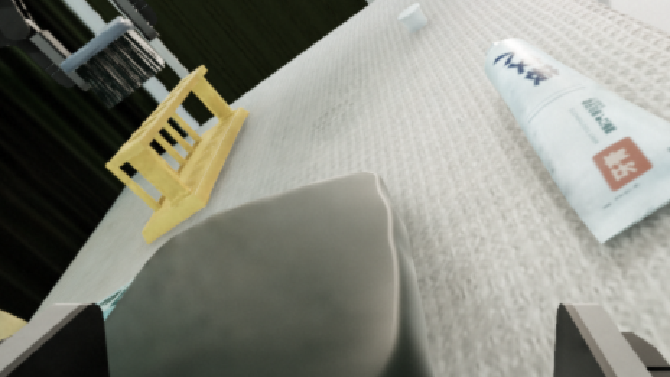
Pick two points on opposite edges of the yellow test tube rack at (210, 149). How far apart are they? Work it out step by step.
Real size ≈ 10.0 cm
Edge pixels: (142, 124), (212, 187)
Size in the image = √((212 - 142)² + (187 - 124)²) = 94 px
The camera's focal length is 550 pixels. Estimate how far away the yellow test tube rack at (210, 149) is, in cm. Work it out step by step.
Depth = focal length × real size / size in the image = 550 × 10.0 / 94 = 58.5 cm
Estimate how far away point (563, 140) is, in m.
0.239
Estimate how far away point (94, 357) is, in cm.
10.1
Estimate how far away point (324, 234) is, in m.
0.189
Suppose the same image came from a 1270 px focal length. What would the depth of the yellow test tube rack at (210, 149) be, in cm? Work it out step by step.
Depth = focal length × real size / size in the image = 1270 × 10.0 / 94 = 135.1 cm
